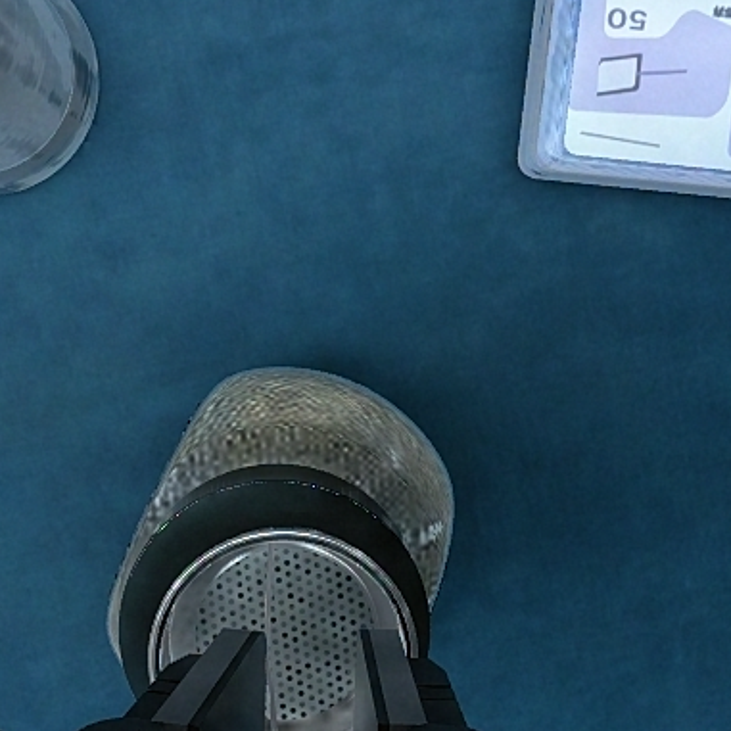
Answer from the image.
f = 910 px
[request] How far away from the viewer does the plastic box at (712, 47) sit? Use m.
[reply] 0.238 m
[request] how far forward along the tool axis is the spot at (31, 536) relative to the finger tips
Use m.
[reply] 0.131 m
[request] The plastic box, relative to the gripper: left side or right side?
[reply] Right
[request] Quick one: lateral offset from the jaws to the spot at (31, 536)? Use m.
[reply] Left by 0.086 m
